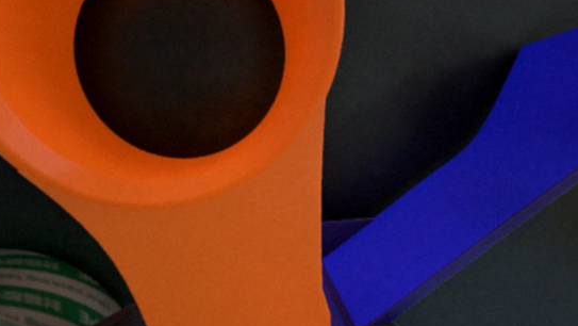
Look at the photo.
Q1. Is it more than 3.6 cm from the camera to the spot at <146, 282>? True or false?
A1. True.

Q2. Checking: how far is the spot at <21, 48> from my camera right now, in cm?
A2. The range from the camera to the spot at <21, 48> is 9.8 cm.

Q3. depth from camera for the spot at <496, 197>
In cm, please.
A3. The estimated depth of the spot at <496, 197> from the camera is 10.4 cm.

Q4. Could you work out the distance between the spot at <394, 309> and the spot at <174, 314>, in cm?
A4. Measured in 3D, the distance from the spot at <394, 309> to the spot at <174, 314> is 4.8 cm.

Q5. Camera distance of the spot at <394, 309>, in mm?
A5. The distance between the lens and the spot at <394, 309> is 91 mm.

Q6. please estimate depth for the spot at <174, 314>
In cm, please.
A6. The distance between the lens and the spot at <174, 314> is 8.7 cm.

